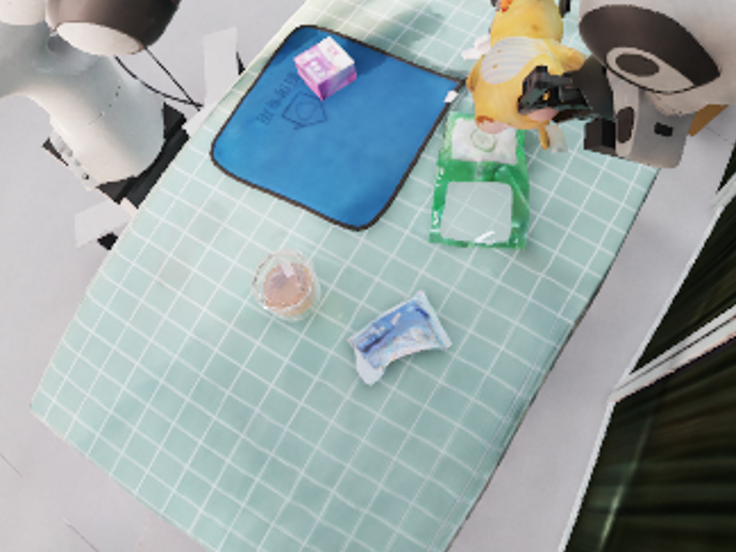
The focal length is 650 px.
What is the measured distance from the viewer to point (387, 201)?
0.902 metres

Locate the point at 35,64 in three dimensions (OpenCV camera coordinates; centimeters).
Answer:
(-39.8, -25.0, 68.1)

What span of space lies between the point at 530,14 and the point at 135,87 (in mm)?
565

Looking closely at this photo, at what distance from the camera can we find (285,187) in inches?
36.44

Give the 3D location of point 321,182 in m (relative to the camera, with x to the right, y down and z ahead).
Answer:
(-0.067, -0.131, 0.920)

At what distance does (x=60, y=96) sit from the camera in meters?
0.760

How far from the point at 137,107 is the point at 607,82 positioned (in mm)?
663

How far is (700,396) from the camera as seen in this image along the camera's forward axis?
0.835 meters

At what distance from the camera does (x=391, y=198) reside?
0.901 meters

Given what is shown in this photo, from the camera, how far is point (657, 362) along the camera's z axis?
1145mm

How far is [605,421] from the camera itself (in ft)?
4.582

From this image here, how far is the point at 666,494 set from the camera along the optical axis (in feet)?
2.686
